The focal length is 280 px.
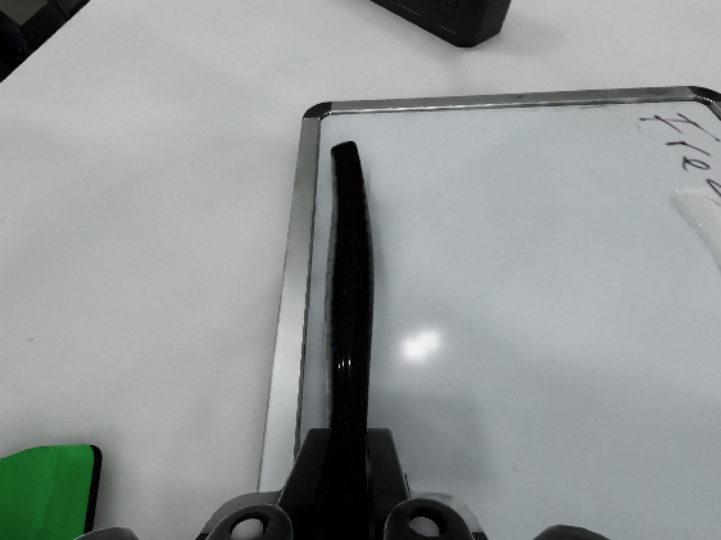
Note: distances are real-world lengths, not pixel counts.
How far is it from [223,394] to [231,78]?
250 millimetres

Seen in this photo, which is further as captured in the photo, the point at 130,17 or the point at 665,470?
the point at 130,17

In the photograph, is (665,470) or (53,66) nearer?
(665,470)

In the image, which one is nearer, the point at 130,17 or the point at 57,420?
the point at 57,420

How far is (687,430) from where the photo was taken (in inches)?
3.99

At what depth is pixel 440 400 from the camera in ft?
0.356

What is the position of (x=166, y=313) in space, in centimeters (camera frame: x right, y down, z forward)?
(-9.7, 2.2, 14.1)

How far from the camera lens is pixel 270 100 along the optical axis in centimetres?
22.4

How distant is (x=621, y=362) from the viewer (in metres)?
0.113

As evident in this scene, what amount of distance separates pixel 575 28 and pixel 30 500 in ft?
1.510

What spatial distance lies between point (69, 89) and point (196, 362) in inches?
10.99

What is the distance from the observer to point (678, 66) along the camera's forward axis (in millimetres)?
231

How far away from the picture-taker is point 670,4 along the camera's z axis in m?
0.281

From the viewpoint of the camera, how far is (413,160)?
172 millimetres

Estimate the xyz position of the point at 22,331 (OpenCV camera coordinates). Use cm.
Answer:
(-16.6, 3.1, 13.8)

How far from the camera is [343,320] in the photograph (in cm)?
9.9

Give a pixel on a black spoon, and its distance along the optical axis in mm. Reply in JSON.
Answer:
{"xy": [353, 377], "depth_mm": 88}

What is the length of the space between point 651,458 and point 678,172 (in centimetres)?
15.8
